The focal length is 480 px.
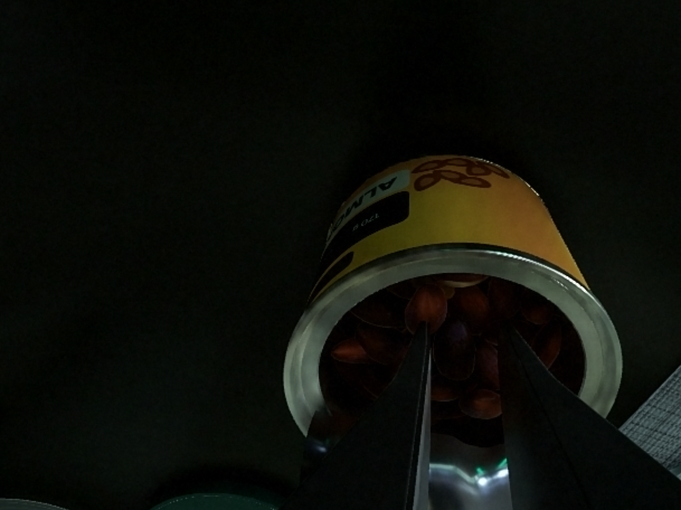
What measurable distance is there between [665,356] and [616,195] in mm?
84

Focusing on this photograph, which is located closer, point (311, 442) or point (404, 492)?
point (404, 492)

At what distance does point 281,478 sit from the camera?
0.253 meters

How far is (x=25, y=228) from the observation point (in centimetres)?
19.0

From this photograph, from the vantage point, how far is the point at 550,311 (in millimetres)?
122

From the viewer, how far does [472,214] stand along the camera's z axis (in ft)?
0.374

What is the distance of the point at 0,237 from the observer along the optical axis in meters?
0.193

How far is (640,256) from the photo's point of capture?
16.1 cm

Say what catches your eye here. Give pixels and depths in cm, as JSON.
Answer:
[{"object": "almond", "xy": [454, 342], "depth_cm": 12.8}]

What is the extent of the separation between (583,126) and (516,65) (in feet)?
0.099

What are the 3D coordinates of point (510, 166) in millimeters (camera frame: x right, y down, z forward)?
(57, -30, 151)

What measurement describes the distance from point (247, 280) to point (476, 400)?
0.098 m

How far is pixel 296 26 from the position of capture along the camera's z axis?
139 millimetres

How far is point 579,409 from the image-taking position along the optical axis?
3.25 inches

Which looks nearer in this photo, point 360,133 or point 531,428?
point 531,428

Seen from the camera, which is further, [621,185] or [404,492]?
[621,185]

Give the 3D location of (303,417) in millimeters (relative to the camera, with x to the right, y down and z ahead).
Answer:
(-9, 43, 134)

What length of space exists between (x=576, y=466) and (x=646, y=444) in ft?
0.622
